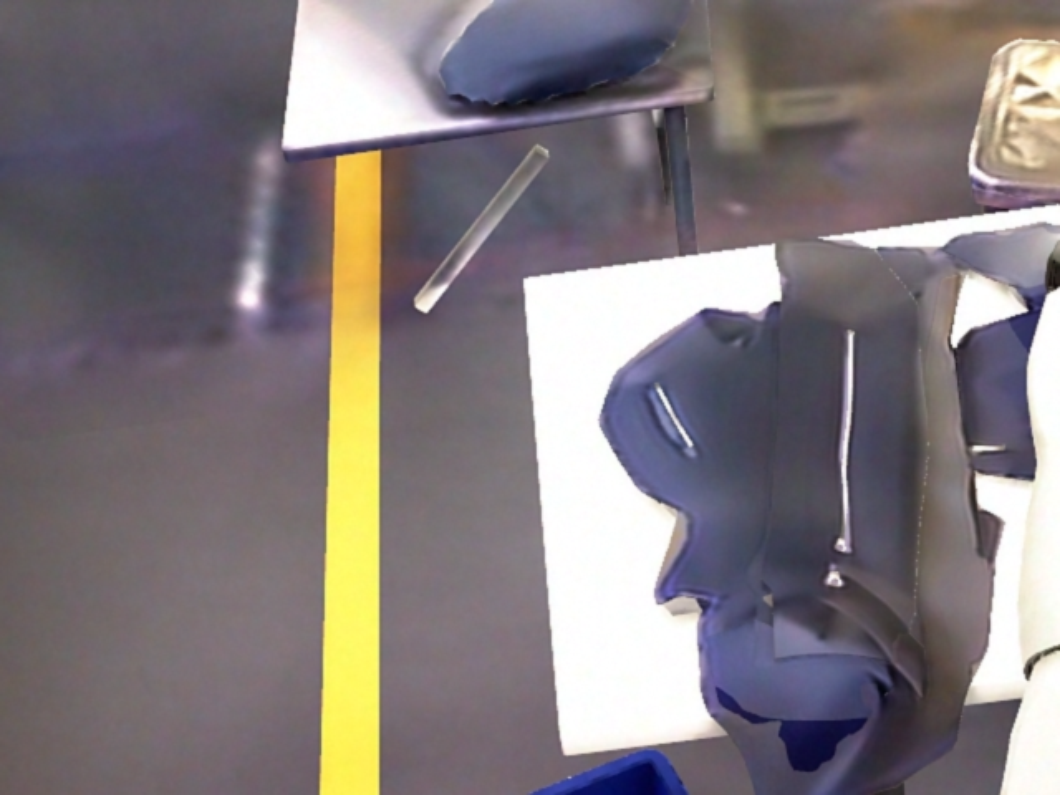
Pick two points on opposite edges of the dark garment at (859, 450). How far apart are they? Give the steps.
True size ≈ 14.0 cm
Edges: (775, 447), (927, 453)
Apparent size = √((927 − 775)² + (453 − 447)²) = 152 px
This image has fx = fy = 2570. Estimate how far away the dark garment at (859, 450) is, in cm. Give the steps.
Distance from the camera = focal length × true size ÷ apparent size = 2570 × 14.0 ÷ 152 = 236.7 cm
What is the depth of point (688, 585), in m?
2.231
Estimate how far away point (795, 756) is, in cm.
214.6
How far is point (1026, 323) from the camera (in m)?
2.441
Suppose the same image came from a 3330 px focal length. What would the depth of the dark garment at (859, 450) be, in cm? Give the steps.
Distance from the camera = focal length × true size ÷ apparent size = 3330 × 14.0 ÷ 152 = 306.7 cm
